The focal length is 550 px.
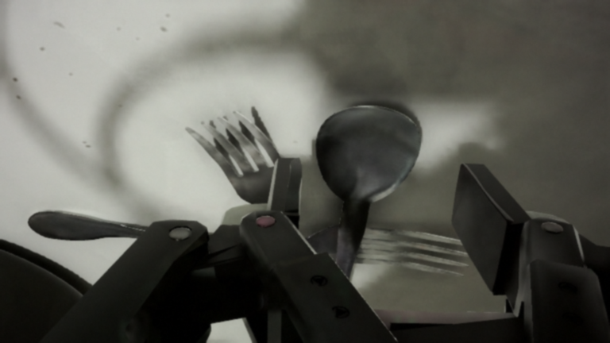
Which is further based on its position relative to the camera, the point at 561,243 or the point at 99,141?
the point at 99,141

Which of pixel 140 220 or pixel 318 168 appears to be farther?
pixel 140 220

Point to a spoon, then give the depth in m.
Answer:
[345,151], 0.211 m

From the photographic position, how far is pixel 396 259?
0.259 meters

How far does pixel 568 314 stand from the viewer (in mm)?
90

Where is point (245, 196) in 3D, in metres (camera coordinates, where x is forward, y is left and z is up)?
(0.224, 0.024, -0.010)

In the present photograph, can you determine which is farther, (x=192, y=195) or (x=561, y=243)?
(x=192, y=195)

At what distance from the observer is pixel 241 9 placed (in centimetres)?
17.3

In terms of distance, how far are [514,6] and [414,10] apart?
32 mm

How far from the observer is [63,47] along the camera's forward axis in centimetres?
18.1

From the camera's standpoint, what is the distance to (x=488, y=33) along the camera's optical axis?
17.9 centimetres

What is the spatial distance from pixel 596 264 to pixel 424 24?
0.092m

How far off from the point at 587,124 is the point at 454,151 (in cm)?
4.9

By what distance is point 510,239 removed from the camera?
13.3 cm

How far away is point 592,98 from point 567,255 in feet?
0.350

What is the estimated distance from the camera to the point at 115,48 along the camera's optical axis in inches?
7.16

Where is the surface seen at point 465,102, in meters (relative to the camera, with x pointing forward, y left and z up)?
(0.198, -0.058, 0.025)

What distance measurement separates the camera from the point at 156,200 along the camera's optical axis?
0.231m
